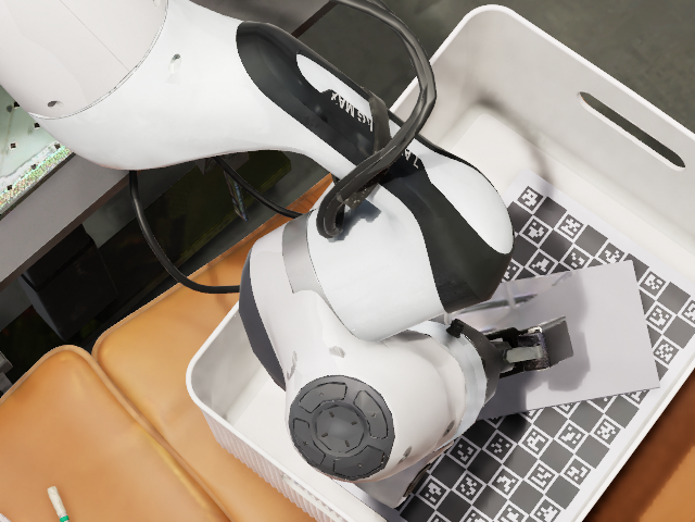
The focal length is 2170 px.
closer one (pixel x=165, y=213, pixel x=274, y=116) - pixel x=274, y=116
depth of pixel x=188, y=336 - 6 feet
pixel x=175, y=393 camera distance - 6 feet
